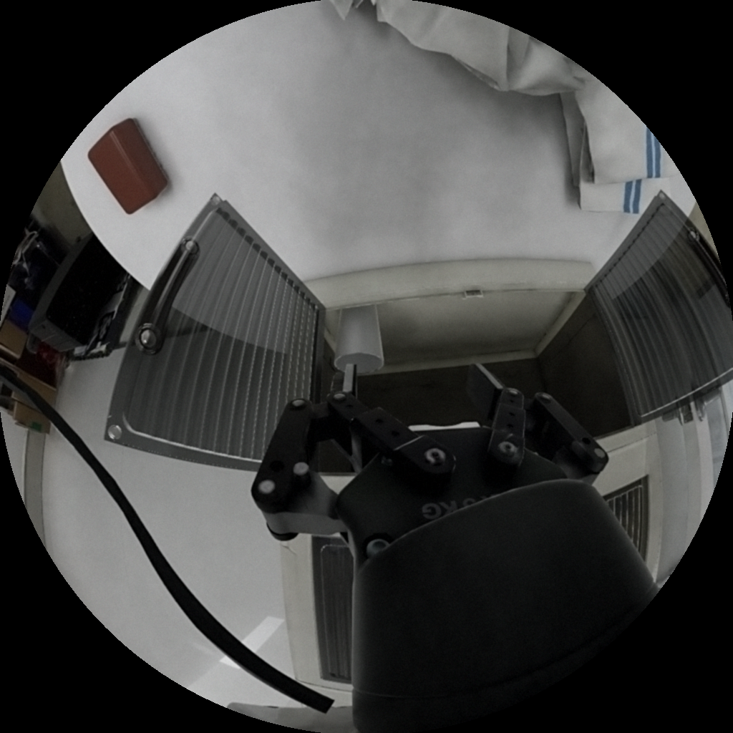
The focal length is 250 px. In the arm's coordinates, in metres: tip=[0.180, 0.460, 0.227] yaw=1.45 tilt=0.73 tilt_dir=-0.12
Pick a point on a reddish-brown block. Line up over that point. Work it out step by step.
Reddish-brown block: at (153, 179)
Going straight down, the gripper lands at: (390, 217)
Offset right in the image: about -0.235 m
Offset up in the image: about 0.101 m
Image right, in the arm's axes = (cos(yaw), sin(yaw)) = (cos(1.45), sin(1.45)) = (0.121, 0.993)
Image up, in the arm's axes = (-sin(yaw), cos(yaw)) = (-0.993, 0.121)
Move = offset right * image right + offset up * image up = -0.235 * (0.121, 0.993) + 0.101 * (-0.993, 0.121) = (-0.129, -0.221) m
Target = tip + move = (0.180, 0.460) + (-0.129, -0.221) = (0.051, 0.239) m
Length of the move = sqrt((-0.129)^2 + (-0.221)^2) = 0.256 m
Already lined up (within 0.02 m)? 0.256 >= 0.02, so no
